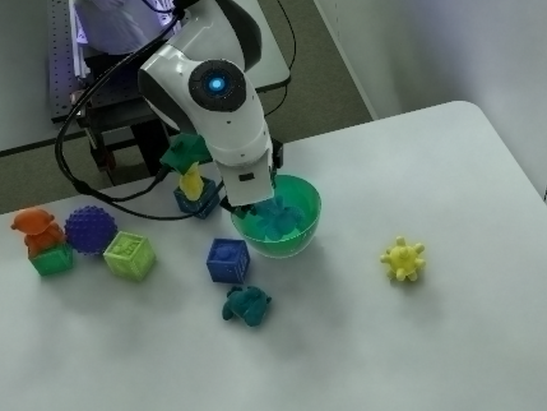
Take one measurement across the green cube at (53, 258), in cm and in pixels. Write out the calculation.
True size: about 6.6 cm
Opposite edges: (33, 264), (72, 254)
Size in the image = sqrt((72 - 33)^2 + (264 - 254)^2) = 40 px
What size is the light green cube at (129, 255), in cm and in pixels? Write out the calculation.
True size: about 7.5 cm
Opposite edges: (110, 242), (149, 268)
Size in the image = sqrt((149 - 110)^2 + (268 - 242)^2) = 47 px
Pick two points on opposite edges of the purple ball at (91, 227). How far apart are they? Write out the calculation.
True size: about 8.1 cm
Opposite edges: (74, 248), (105, 210)
Size in the image = sqrt((105 - 74)^2 + (248 - 210)^2) = 49 px
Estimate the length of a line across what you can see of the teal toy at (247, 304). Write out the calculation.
True size: about 6.4 cm
Opposite edges: (227, 299), (266, 309)
Size in the image = sqrt((266 - 227)^2 + (309 - 299)^2) = 40 px
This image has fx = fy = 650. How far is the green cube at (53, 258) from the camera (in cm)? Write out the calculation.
Distance = focal length * true size / size in the image = 650 * 6.6 / 40 = 107.2 cm
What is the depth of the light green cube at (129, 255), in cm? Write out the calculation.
Distance = focal length * true size / size in the image = 650 * 7.5 / 47 = 103.7 cm
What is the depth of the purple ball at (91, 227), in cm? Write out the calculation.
Distance = focal length * true size / size in the image = 650 * 8.1 / 49 = 107.4 cm
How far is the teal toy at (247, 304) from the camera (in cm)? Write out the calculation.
Distance = focal length * true size / size in the image = 650 * 6.4 / 40 = 104.0 cm
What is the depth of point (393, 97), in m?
1.993
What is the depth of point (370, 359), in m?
0.978
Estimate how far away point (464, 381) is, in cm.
94.7
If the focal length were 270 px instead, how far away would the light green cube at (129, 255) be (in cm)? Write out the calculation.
Distance = focal length * true size / size in the image = 270 * 7.5 / 47 = 43.1 cm
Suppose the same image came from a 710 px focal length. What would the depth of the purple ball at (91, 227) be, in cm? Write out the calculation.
Distance = focal length * true size / size in the image = 710 * 8.1 / 49 = 117.4 cm
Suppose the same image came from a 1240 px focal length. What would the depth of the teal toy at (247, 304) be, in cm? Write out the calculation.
Distance = focal length * true size / size in the image = 1240 * 6.4 / 40 = 198.4 cm
